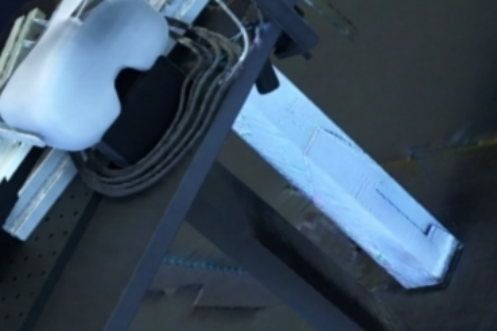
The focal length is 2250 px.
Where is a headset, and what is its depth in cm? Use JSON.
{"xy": [81, 101], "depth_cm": 226.4}
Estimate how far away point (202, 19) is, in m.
2.475
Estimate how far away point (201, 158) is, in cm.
227.5
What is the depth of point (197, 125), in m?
2.292
